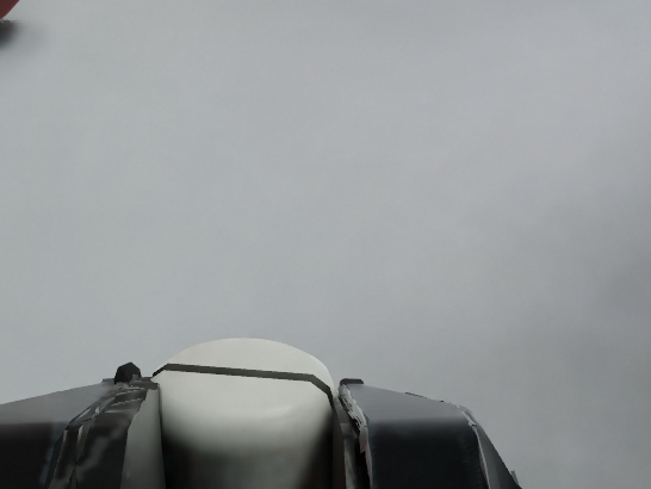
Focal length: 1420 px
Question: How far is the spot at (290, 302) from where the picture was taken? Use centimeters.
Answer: Maybe 25.1 cm.

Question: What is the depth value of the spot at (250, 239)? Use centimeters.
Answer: Depth: 26.7 cm.

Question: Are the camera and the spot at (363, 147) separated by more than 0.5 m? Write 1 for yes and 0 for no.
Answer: 0

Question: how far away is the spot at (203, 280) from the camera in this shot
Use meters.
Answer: It's roughly 0.257 m from the lens.

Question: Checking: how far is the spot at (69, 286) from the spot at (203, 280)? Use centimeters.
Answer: About 2.5 cm, straight-line.

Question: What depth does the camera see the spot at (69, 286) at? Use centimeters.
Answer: Approximately 25.8 cm.

